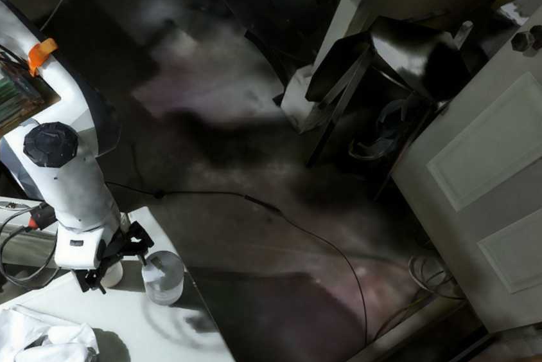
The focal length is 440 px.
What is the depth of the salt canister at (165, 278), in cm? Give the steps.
Actual size ≈ 8.0 cm
Edges: (143, 278), (183, 278)
Apparent size = 183 − 143 = 40 px
Depth = focal length × actual size / apparent size = 440 × 8.0 / 40 = 88.0 cm
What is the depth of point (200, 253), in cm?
201.3
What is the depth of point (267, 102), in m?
2.33
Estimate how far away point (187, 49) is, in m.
2.40
